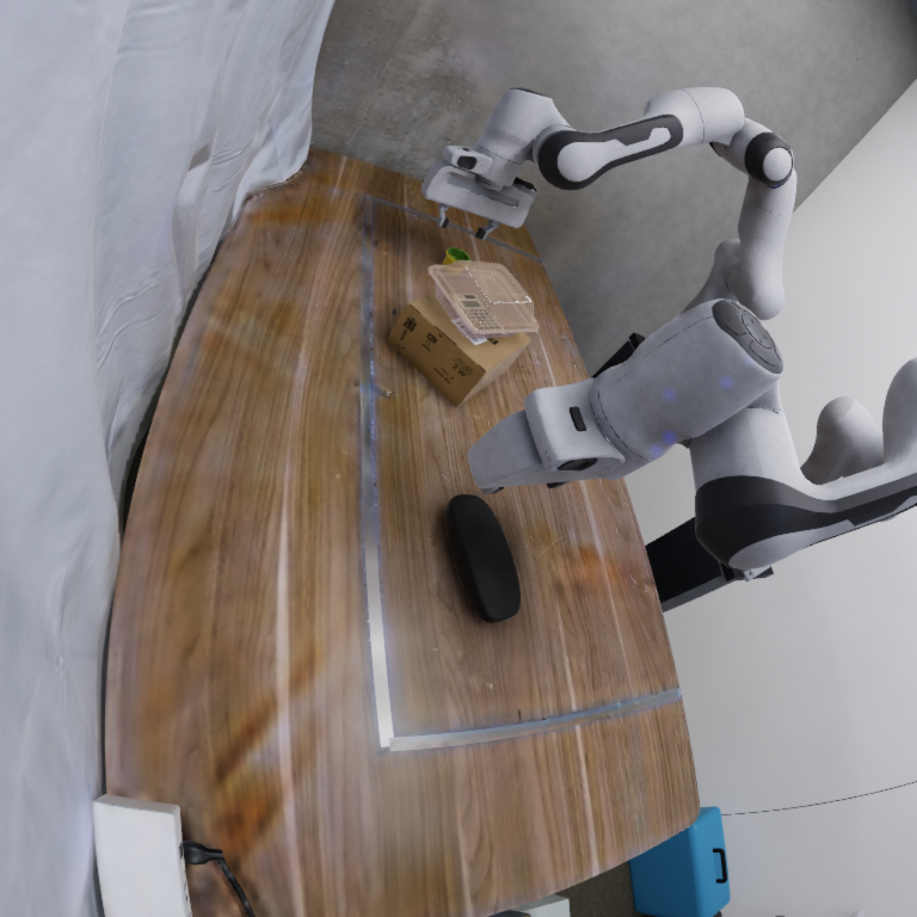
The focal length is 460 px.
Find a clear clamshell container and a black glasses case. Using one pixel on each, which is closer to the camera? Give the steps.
Clear clamshell container: at (480, 307), depth ≈ 59.0 cm
Black glasses case: at (491, 568), depth ≈ 51.4 cm
Compare the depths: 51.4 < 59.0
Closer: black glasses case
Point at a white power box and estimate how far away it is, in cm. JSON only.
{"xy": [148, 880], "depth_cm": 19.0}
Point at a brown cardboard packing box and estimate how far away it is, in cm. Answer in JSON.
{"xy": [441, 355], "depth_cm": 64.3}
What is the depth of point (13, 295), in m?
0.119
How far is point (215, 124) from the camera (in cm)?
30.4
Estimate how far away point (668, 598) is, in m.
0.904
